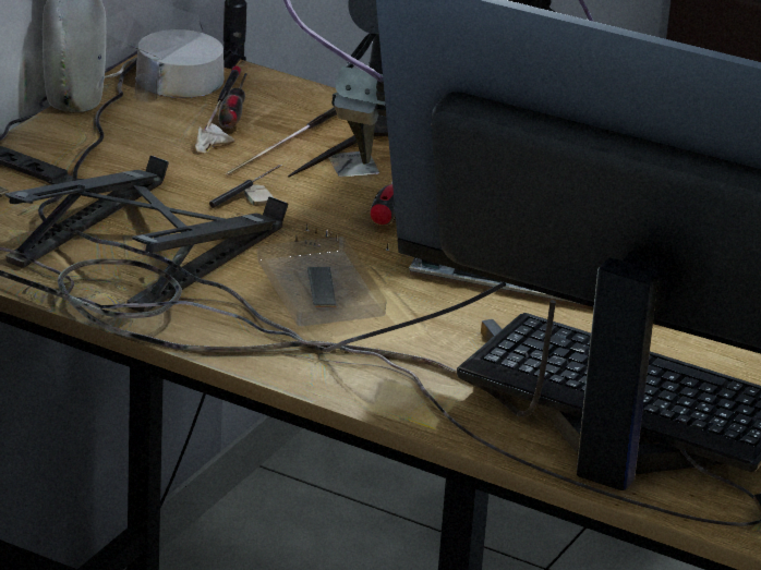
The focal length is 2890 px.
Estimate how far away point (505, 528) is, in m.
3.871
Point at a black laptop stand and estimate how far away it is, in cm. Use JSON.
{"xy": [238, 243], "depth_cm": 292.1}
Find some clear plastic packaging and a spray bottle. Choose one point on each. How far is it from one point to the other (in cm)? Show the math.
Clear plastic packaging: pixel (340, 257), depth ≈ 292.7 cm
Spray bottle: pixel (72, 27), depth ≈ 310.2 cm
Difference in the image plane ≈ 39.2 cm
Depth difference = 310.2 - 292.7 = 17.5 cm
Straight-line distance = √(difference in the image plane² + depth difference²) = √(39.2² + 17.5²) = 42.9 cm
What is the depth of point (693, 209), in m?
2.505
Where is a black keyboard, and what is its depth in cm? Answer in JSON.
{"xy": [746, 413], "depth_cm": 267.2}
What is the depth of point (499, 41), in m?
2.513
